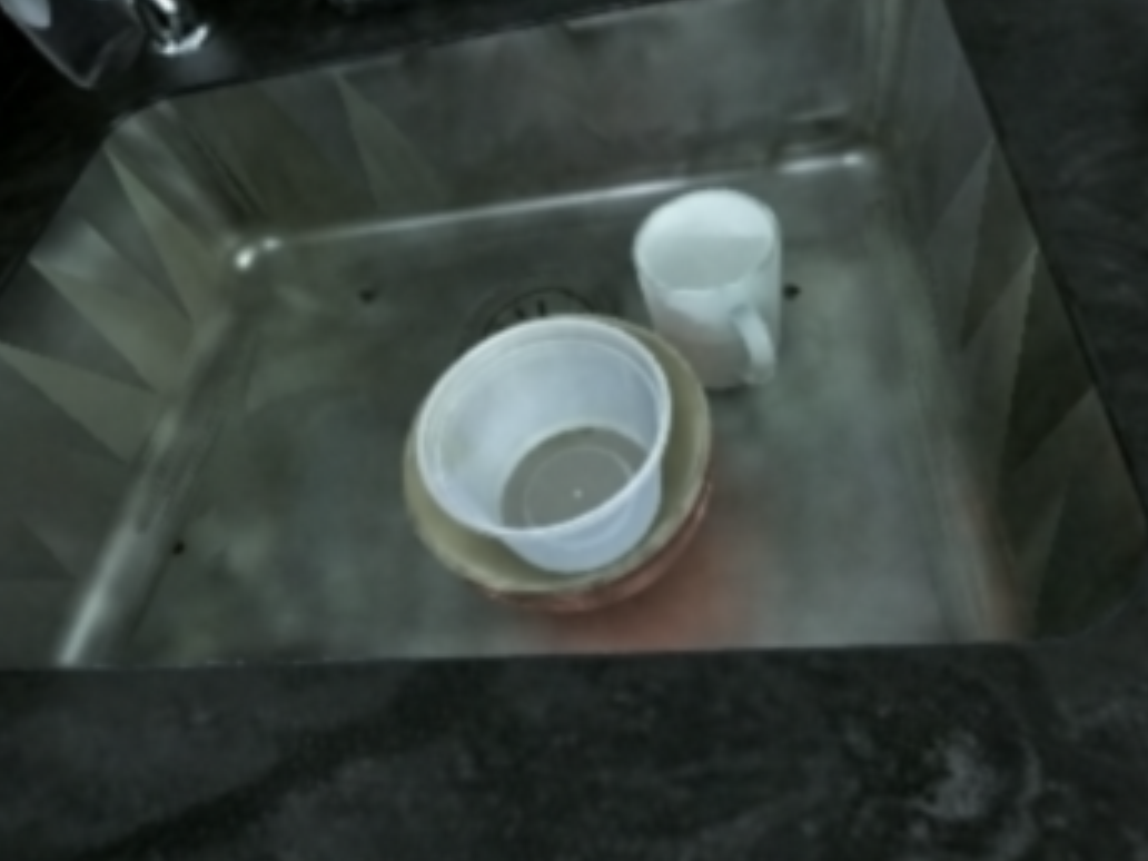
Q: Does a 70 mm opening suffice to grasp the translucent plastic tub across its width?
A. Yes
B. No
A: B
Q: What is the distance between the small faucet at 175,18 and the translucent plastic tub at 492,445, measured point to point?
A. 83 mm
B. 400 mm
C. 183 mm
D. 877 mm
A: B
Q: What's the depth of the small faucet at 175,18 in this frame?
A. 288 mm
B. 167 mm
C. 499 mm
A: C
